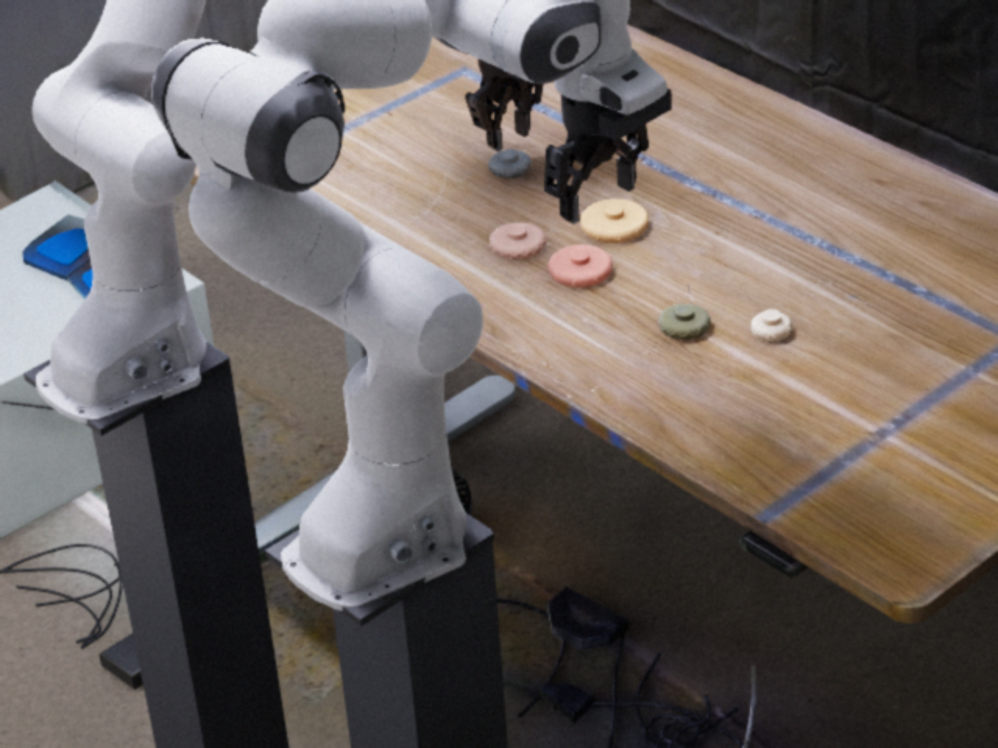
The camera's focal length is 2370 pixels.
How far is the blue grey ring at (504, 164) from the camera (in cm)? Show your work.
True span: about 6.2 cm
Opposite edges: (488, 164), (531, 164)
Span in pixels = 531 - 488 = 43 px
Distance = focal length * true span / span in pixels = 2370 * 6.2 / 43 = 341.7 cm
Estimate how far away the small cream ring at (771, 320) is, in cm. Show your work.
True span: about 5.1 cm
Opposite edges: (751, 325), (791, 325)
Span in pixels = 791 - 751 = 40 px
Distance = focal length * true span / span in pixels = 2370 * 5.1 / 40 = 302.2 cm
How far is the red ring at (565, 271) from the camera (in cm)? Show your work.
True span: about 8.7 cm
Opposite edges: (547, 266), (612, 266)
Span in pixels = 612 - 547 = 65 px
Distance = focal length * true span / span in pixels = 2370 * 8.7 / 65 = 317.2 cm
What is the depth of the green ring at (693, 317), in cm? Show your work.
True span: about 6.7 cm
Opposite edges: (658, 321), (710, 321)
Span in pixels = 710 - 658 = 52 px
Distance = focal length * true span / span in pixels = 2370 * 6.7 / 52 = 305.4 cm
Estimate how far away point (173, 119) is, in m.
2.310
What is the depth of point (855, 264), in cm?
314.7
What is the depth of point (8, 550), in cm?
411.4
